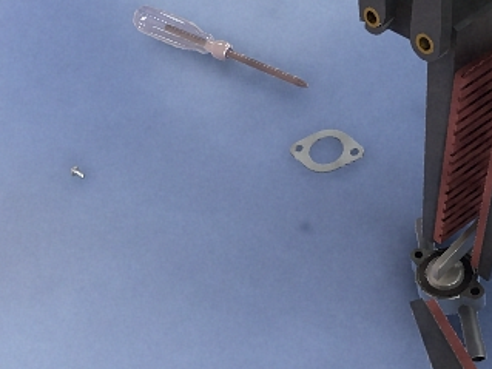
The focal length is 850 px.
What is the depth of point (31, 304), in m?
0.362
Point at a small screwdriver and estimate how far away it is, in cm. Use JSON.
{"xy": [175, 27], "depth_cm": 39.3}
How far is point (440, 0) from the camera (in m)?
0.217
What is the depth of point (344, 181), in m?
0.333
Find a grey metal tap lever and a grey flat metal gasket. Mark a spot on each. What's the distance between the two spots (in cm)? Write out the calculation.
Grey metal tap lever: at (441, 270), depth ≈ 27.8 cm
Grey flat metal gasket: at (349, 142), depth ≈ 33.9 cm
Difference in the image plane ≈ 5.3 cm
Depth difference = 33.9 - 27.8 = 6.1 cm
Total distance = √(difference in the image plane² + depth difference²) = √(5.3² + 6.1²) = 8.1 cm
